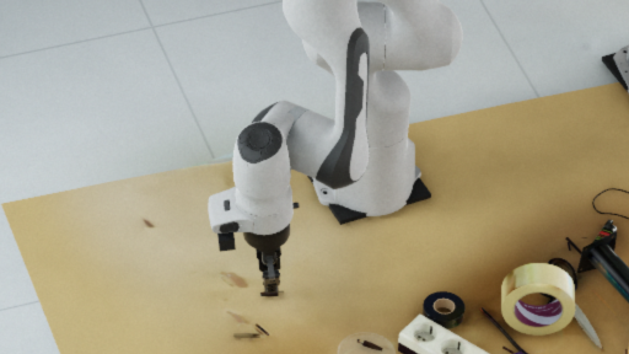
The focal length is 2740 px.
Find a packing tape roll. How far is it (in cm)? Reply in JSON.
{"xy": [544, 274], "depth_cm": 436.3}
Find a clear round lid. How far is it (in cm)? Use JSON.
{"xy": [349, 348], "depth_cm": 438.2}
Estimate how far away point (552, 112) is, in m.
4.822
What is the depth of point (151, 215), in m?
4.572
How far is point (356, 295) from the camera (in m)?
4.470
